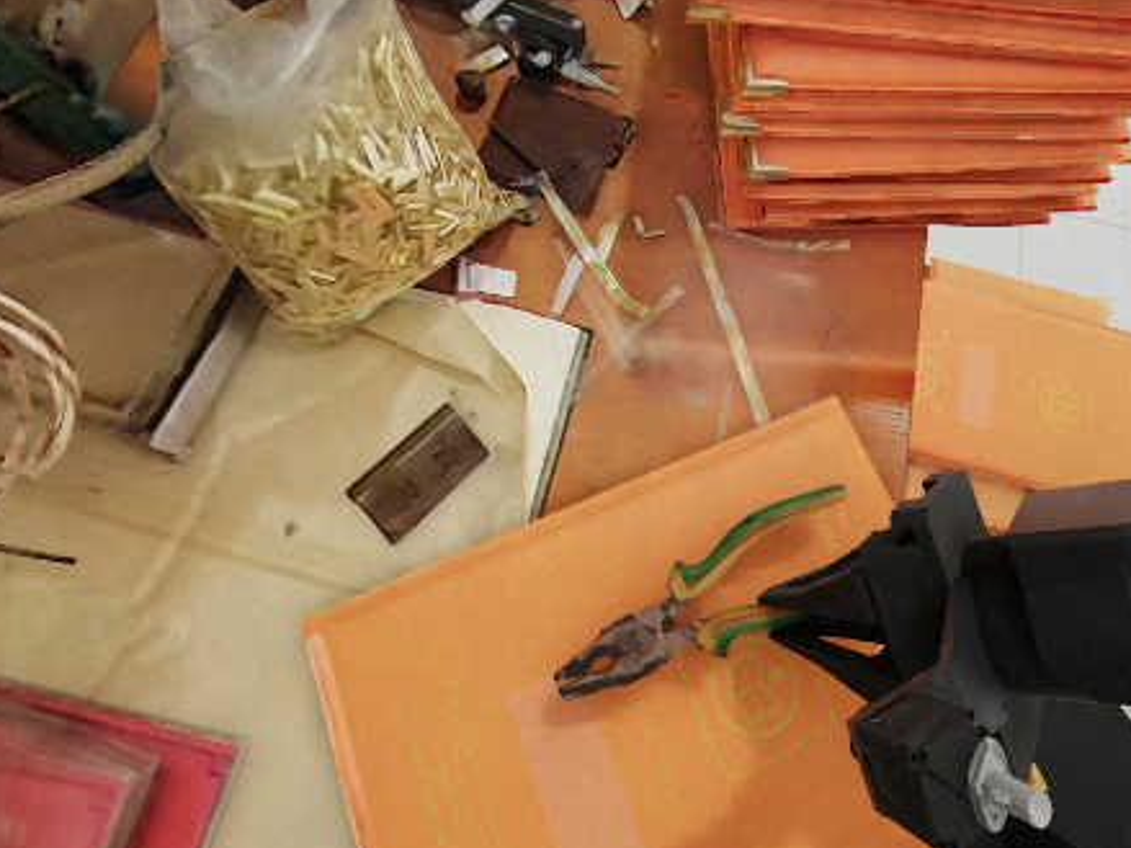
**What length does the small dark tag at <423, 480> have? No need to be exact.**
8cm

**Does the small dark tag at <423, 480> or the green handled pliers at <632, 640> sit farther from the camera?**
the small dark tag

**What would you say the width of the small dark tag at <423, 480> is? No need to be exact.**
5cm

